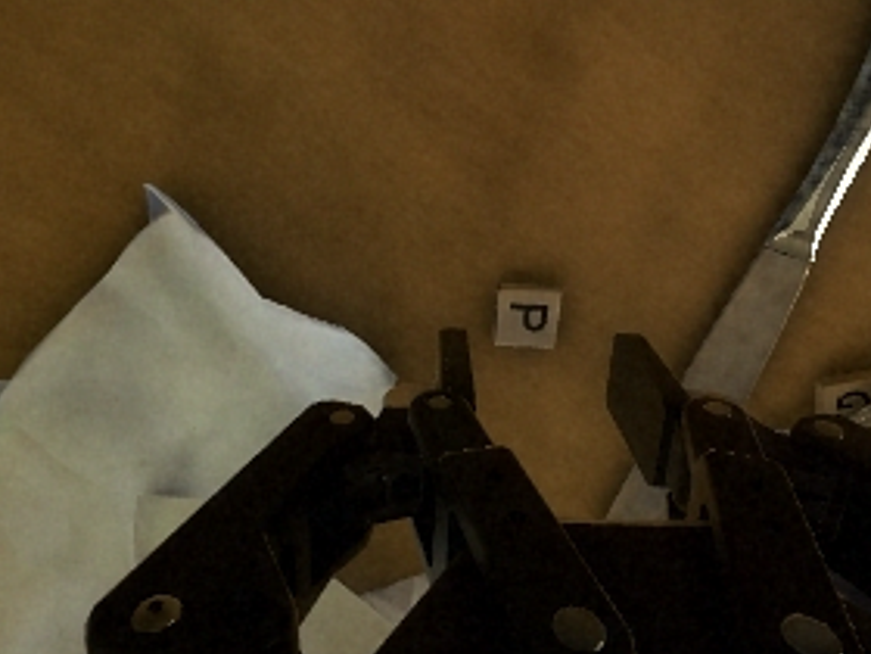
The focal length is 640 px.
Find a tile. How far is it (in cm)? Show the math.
Location: (524, 316)
Endpoints: (494, 312), (559, 318)
Apparent span = √((559 − 494)² + (318 − 312)²) = 65 px
True span ≈ 1.9 cm
Depth = focal length × true span ÷ apparent span = 640 × 1.9 ÷ 65 = 18.7 cm
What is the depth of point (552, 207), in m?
0.183
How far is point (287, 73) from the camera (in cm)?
17.0
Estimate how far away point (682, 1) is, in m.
0.164
